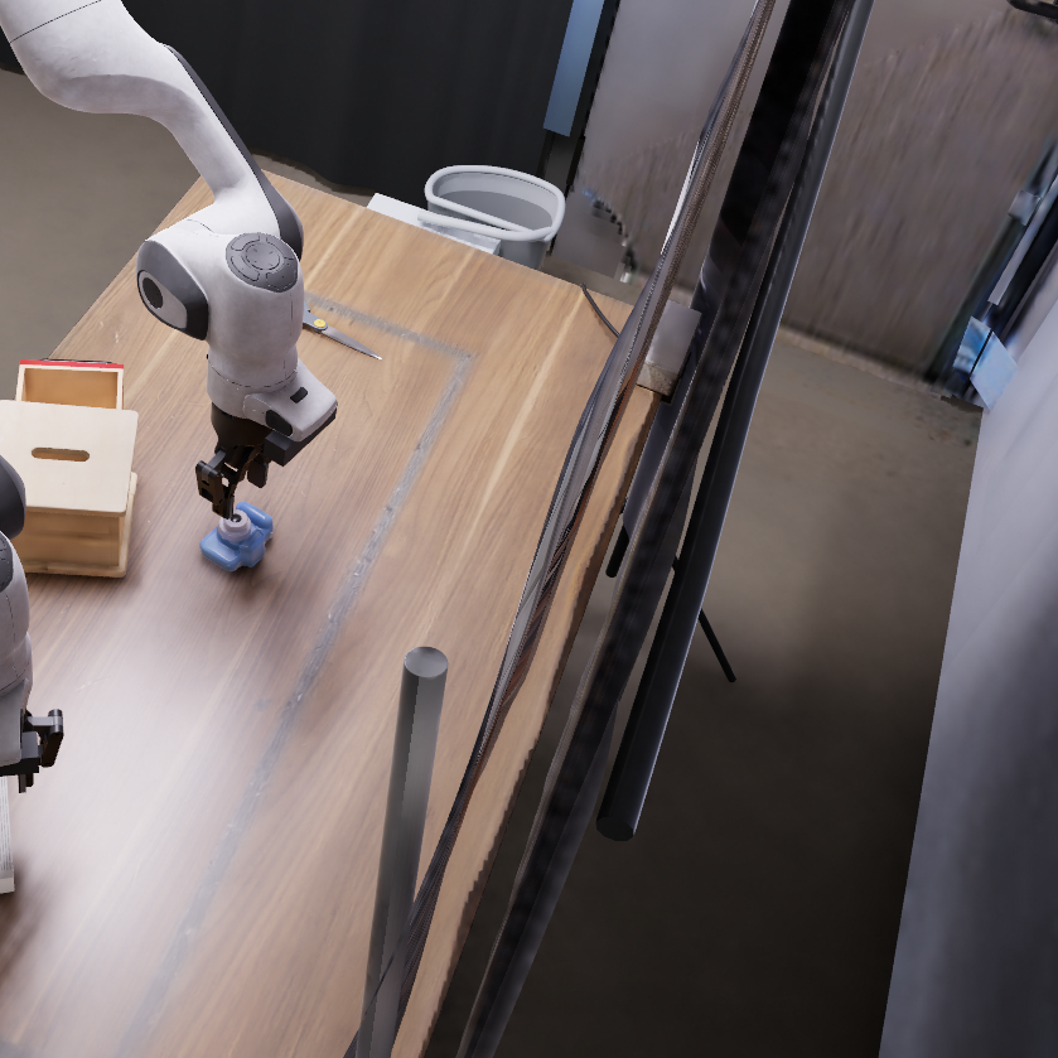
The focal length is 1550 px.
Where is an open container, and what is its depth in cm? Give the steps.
Location: (498, 196)
Endpoints: (429, 178), (556, 233)
Size in pixels = sqrt((556 - 429)**2 + (233 - 178)**2) = 138 px
Actual size ~ 28.9 cm
Distance = focal length * actual size / size in pixels = 1550 * 28.9 / 138 = 324.6 cm
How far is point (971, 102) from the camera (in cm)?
306.0
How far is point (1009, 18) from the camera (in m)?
2.925
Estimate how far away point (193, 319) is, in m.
1.483
